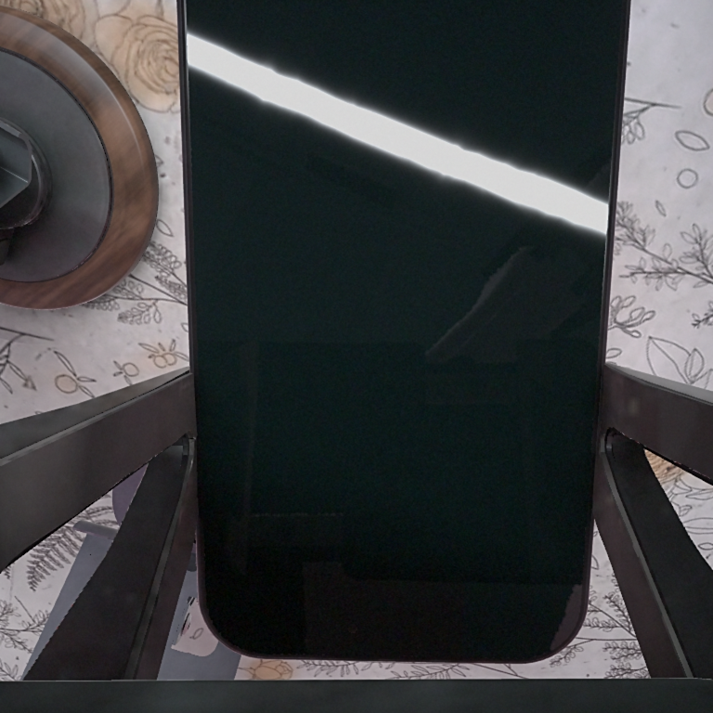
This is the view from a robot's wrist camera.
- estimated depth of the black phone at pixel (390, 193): 88 millimetres.
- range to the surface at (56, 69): 160 millimetres.
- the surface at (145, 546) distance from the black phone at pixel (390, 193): 68 millimetres.
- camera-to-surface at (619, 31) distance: 84 millimetres.
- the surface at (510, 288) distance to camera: 90 millimetres.
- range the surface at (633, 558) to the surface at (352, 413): 49 millimetres.
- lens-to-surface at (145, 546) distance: 82 millimetres.
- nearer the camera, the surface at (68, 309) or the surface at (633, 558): The surface at (633, 558).
